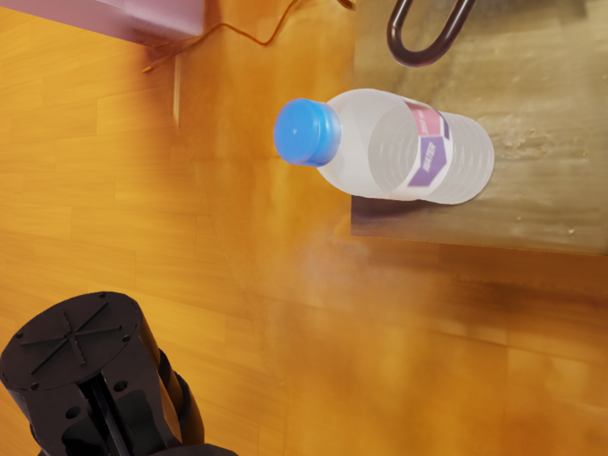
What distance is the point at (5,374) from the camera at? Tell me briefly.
The depth is 253 mm.
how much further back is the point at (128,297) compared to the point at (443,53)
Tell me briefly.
46 mm farther.
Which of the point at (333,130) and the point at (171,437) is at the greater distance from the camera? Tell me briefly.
The more distant is the point at (333,130).
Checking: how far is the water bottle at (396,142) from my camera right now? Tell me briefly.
It's about 294 mm away.
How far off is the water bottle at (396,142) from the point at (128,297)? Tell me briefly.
Close to 158 mm.
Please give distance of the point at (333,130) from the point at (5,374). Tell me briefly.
Around 185 mm, point to point.
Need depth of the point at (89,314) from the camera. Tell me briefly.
I'd estimate 278 mm.
